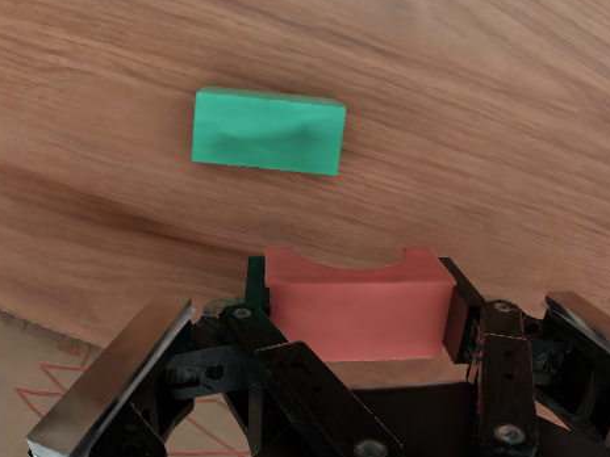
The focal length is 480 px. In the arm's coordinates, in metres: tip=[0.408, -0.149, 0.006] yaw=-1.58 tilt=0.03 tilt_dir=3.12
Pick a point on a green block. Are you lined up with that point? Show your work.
Green block: at (295, 141)
Going straight down, the gripper lands at: (326, 216)
Error right in the picture: about -0.018 m
Error up in the picture: about 0.043 m
Picture right, in the arm's axes = (cos(yaw), sin(yaw)) = (cos(-1.58), sin(-1.58)) = (-0.009, -1.000)
Picture up, in the arm's axes = (-sin(yaw), cos(yaw)) = (1.000, -0.009)
Move = error right * picture right + error up * picture up = -0.018 * (-0.009, -1.000) + 0.043 * (1.000, -0.009) = (0.043, 0.018) m
Target = tip + move = (0.408, -0.149) + (0.043, 0.018) = (0.451, -0.131) m
Distance to move = sqrt(0.043^2 + 0.018^2) = 0.047 m
Lined up (within 0.02 m)? 0.047 >= 0.02, so no
